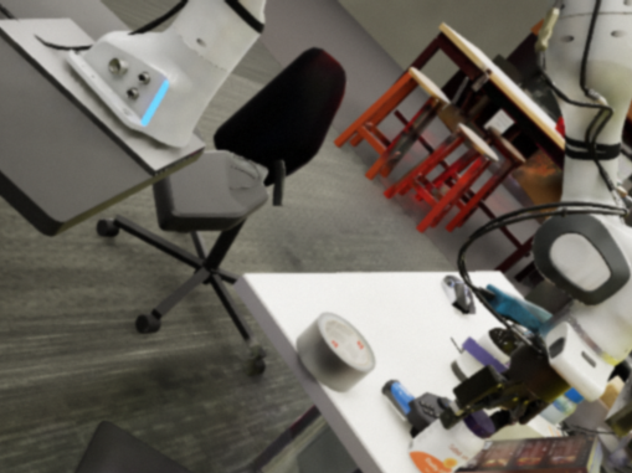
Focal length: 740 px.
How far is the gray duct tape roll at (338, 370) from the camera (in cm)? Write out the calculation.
Actual size ≈ 10.2 cm
Opposite edges: (308, 325), (362, 379)
Size in pixels = √((362 − 308)² + (379 − 325)²) = 76 px
Distance = focal length × actual size / size in pixels = 740 × 10.2 / 76 = 99.3 cm
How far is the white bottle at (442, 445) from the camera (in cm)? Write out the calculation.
Actual size ≈ 6.3 cm
Opposite edges: (428, 427), (459, 466)
Size in pixels = √((459 − 428)² + (466 − 427)²) = 50 px
Distance = focal length × actual size / size in pixels = 740 × 6.3 / 50 = 93.2 cm
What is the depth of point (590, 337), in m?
0.843
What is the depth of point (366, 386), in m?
1.054
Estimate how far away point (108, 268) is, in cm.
217.4
